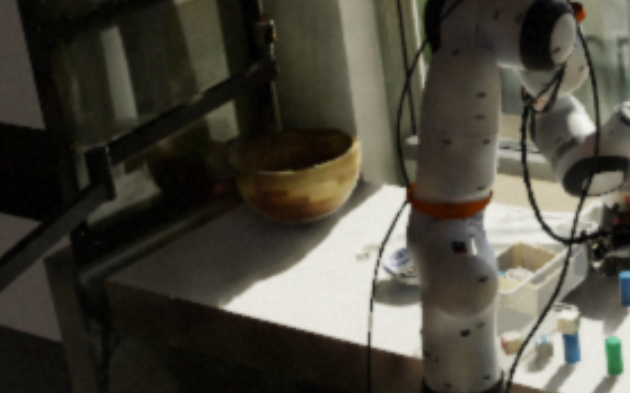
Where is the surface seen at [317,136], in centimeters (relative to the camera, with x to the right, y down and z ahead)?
(0.6, -14.0, 331.7)

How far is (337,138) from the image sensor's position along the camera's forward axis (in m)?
3.285

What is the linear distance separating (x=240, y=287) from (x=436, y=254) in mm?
1086

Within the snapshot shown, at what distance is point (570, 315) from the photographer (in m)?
2.387

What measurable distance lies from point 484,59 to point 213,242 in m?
1.413

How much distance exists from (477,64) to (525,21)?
0.085 m

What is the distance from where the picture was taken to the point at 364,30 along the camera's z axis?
3292mm

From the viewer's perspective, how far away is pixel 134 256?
316.6 centimetres

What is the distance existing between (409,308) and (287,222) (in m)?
0.560

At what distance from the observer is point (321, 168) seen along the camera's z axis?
3.073 metres

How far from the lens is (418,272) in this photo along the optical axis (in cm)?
190.6

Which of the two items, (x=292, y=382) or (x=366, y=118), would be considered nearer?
(x=366, y=118)

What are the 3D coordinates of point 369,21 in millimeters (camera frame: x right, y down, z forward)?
(127, -408, 3300)

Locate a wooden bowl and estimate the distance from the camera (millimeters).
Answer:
[305,193], 3088 millimeters

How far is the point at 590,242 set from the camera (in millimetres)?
2336

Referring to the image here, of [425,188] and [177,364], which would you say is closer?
[425,188]

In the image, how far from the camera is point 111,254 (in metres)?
3.115

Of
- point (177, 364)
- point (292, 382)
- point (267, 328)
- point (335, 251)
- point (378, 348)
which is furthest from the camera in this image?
point (292, 382)
